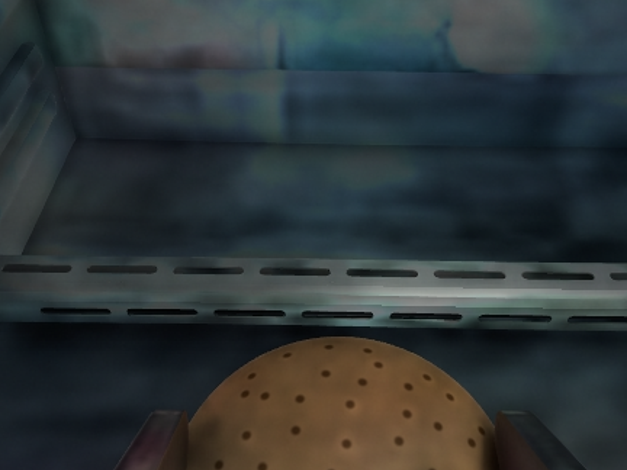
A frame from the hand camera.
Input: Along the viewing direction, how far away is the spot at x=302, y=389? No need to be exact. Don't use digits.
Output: twelve centimetres
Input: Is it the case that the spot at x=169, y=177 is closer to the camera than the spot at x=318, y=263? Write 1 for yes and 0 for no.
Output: 0
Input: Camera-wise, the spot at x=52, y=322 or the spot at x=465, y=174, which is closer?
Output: the spot at x=52, y=322
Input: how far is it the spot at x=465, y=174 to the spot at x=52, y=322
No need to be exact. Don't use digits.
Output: fifteen centimetres
